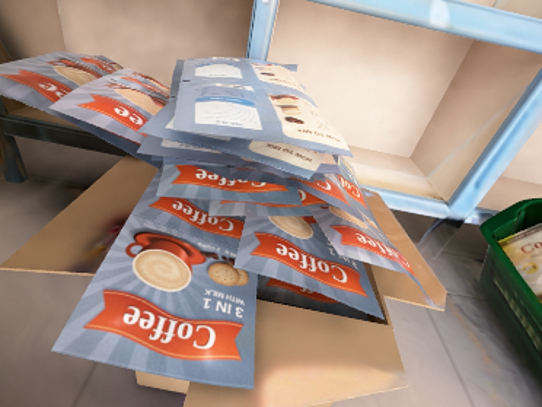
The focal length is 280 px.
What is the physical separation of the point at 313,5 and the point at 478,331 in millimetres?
827

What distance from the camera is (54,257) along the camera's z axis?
281 mm

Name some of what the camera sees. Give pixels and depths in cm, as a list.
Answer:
- coffee sachet strip (277,97): 24.2 cm

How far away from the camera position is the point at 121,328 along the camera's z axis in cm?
18.7

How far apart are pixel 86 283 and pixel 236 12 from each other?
703 millimetres

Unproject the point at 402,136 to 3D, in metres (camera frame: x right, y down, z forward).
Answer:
(0.395, -0.201, 0.880)

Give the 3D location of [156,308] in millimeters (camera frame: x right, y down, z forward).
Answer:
(-86, 79, 207)

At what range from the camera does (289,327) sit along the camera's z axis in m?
0.258

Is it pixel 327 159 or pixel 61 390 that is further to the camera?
pixel 61 390

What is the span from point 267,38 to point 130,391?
59.6 cm

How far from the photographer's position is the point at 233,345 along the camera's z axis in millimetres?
213

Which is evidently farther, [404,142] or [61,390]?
[404,142]

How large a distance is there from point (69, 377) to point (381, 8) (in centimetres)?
73.3

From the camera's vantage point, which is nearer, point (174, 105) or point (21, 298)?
point (174, 105)

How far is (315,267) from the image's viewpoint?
237 millimetres

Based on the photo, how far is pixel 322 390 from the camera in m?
0.221

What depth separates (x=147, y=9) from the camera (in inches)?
28.03

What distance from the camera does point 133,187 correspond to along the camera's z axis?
0.397m
